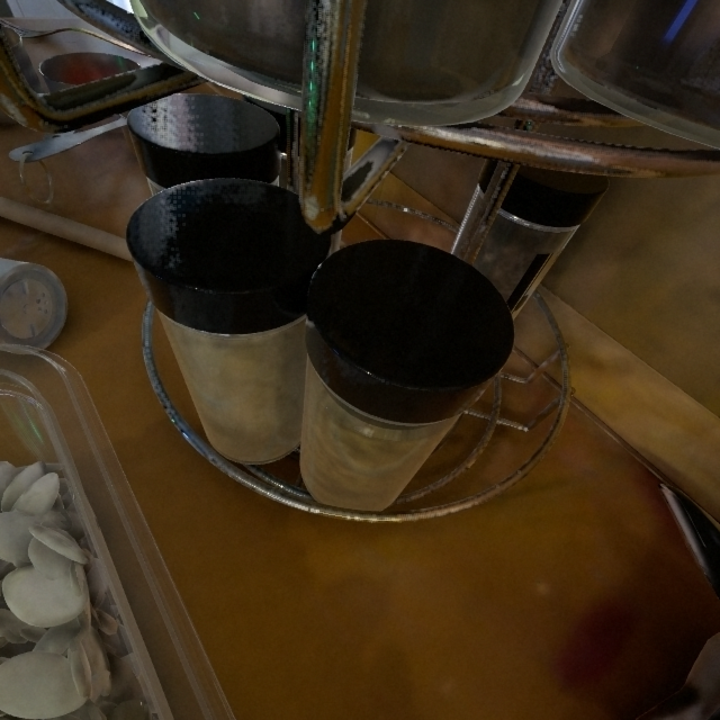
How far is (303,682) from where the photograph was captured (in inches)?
4.70

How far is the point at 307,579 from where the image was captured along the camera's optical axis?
0.448 ft

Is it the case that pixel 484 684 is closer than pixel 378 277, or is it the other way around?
pixel 378 277

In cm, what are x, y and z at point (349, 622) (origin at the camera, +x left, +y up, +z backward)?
(0.4, -9.4, -13.1)

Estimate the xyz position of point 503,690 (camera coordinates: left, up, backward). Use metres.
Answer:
(-0.049, -0.113, -0.125)

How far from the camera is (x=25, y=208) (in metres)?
0.218

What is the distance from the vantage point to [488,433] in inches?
6.49

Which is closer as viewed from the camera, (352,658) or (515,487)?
(352,658)

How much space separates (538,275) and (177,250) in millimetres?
137

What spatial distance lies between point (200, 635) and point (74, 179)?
0.983ft

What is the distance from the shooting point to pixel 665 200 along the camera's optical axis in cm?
14.1

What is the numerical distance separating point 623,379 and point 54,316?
282mm

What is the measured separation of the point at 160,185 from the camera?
0.361ft

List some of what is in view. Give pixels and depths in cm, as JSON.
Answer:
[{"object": "measuring cup", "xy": [41, 151], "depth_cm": 21.4}]

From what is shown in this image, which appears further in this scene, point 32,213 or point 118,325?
point 32,213

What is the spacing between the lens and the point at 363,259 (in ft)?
0.273

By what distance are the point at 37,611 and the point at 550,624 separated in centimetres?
16.3

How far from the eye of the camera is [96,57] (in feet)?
1.021
